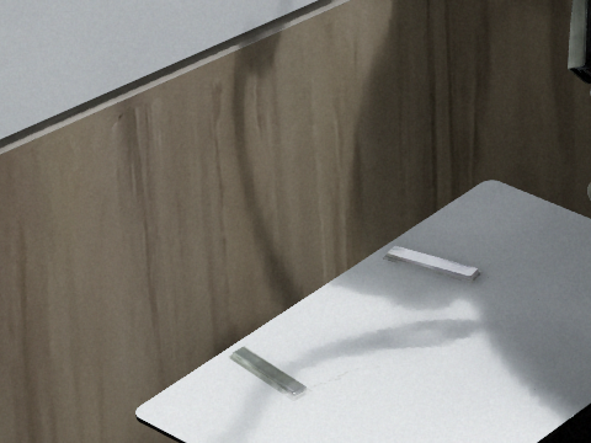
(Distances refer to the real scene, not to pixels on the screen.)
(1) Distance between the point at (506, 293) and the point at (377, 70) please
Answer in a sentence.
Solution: As the crow flies, the point at (506, 293) to the point at (377, 70) is 0.37 m.
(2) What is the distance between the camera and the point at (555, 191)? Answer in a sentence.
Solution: The range from the camera to the point at (555, 191) is 2.32 m.
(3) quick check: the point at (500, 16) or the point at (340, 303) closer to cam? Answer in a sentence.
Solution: Of the point at (500, 16) and the point at (340, 303), the camera is closer to the point at (340, 303).
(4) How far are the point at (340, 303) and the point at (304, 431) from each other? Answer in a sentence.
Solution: The segment joining the point at (340, 303) and the point at (304, 431) has a length of 0.12 m.
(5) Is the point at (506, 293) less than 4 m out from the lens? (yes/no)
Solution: Yes
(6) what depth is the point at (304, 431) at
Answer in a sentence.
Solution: From where the picture was taken, the point at (304, 431) is about 1.73 m away.
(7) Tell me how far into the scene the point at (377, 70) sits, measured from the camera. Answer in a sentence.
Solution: Relative to the camera, the point at (377, 70) sits at a depth of 2.15 m.
